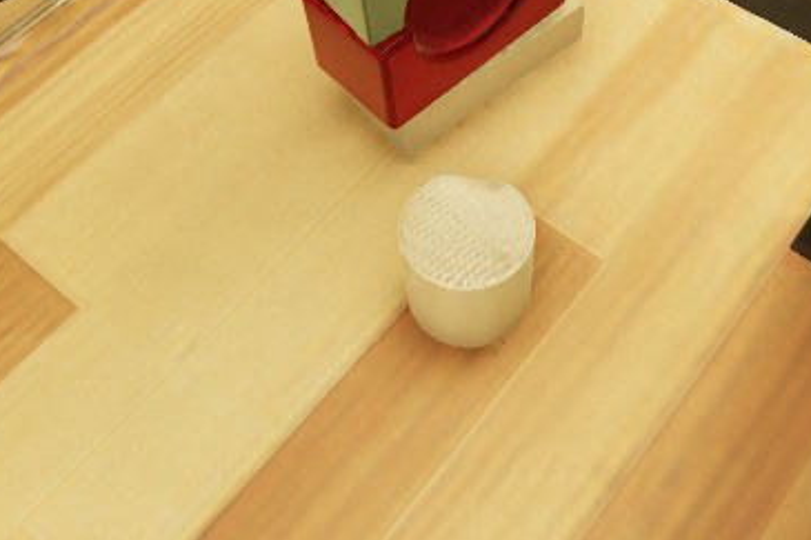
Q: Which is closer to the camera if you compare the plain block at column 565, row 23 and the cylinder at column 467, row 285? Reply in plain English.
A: The cylinder is closest.
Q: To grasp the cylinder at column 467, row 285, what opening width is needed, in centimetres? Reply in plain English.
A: Close to 2.6 centimetres.
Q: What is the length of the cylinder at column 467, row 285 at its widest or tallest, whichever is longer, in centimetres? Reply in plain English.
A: Around 3.8 centimetres, longest side.
